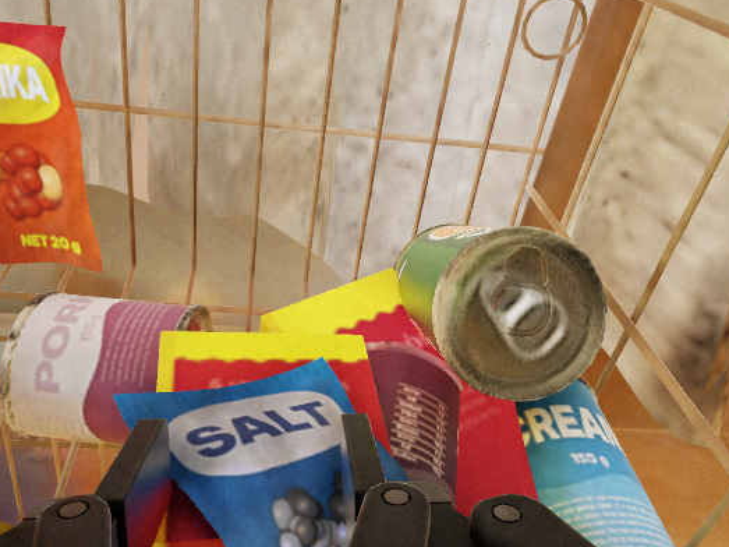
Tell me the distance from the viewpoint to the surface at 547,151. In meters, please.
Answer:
Maybe 0.299 meters.
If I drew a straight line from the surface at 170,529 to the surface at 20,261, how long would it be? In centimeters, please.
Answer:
I get 12.1 centimeters.
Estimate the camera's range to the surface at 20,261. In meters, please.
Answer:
0.215 meters.
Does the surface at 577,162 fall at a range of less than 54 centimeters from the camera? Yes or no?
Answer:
yes
